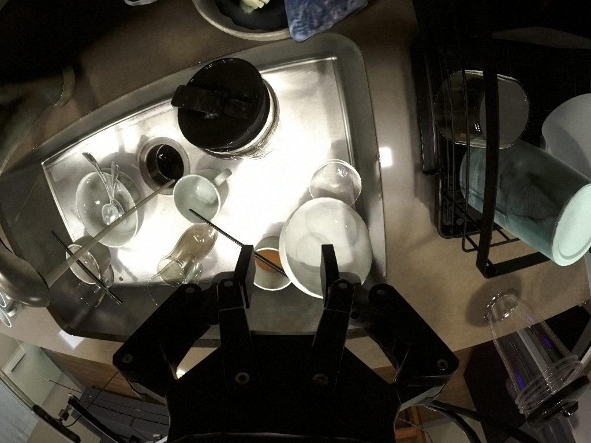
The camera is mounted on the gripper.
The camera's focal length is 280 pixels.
closer one? the white mug at [204, 193] / the spot at [430, 243] -> the spot at [430, 243]
Determine the additional camera distance of the clear blender cup at [538, 364] over the spot at [324, 374]. -> 13 centimeters
Range to the spot at [88, 332]? -> 47 centimeters
depth from camera for the spot at [202, 329] -> 13 centimeters
